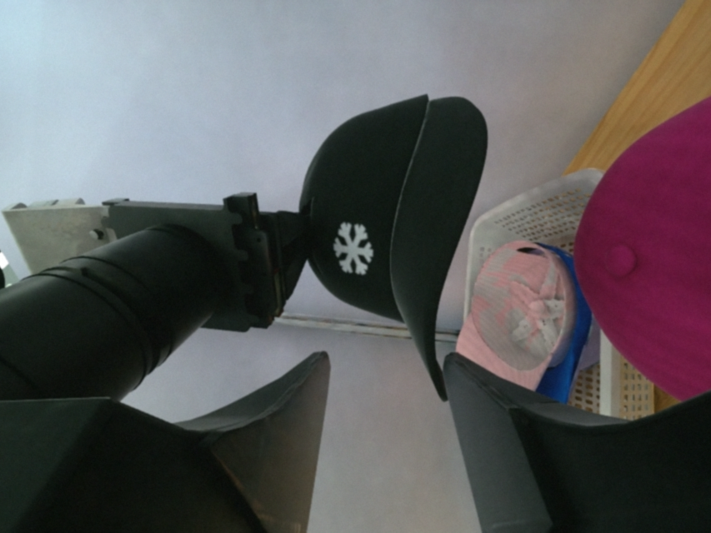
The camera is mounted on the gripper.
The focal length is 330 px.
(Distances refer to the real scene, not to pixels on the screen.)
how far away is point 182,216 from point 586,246 8.4 in
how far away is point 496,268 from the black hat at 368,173 15.6 in
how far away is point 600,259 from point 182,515 7.5 in
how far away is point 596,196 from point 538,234 15.2 in
